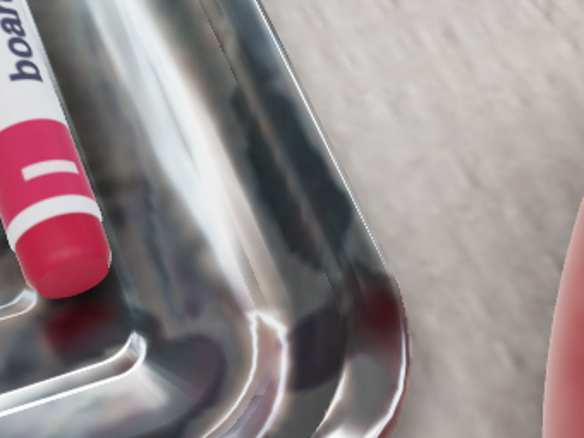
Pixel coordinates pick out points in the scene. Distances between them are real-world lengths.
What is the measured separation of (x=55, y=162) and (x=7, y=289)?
24 mm

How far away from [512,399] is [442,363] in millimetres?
13

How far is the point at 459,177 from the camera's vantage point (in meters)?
0.236

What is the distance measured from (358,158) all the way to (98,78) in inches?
2.03

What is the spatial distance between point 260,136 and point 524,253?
53 millimetres

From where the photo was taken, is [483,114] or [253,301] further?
[483,114]

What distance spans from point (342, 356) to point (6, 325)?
5.7 centimetres

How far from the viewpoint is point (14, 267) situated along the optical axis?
21.4 cm

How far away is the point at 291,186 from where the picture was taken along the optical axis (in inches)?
8.38

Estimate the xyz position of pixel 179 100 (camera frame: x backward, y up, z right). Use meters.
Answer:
(-0.231, 0.022, -0.021)

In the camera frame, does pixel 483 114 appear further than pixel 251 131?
Yes

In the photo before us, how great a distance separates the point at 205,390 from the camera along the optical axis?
20.7 centimetres

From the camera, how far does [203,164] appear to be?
0.738 ft

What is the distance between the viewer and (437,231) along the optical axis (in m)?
0.229

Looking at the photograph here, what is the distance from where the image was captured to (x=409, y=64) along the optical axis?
0.248 meters

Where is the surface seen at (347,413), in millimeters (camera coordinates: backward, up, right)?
(-190, -29, 8)

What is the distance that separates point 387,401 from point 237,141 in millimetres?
57

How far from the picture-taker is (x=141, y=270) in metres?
0.217

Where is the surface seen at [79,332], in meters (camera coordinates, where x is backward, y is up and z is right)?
(-0.209, -0.019, -0.036)

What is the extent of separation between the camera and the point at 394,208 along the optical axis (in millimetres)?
231
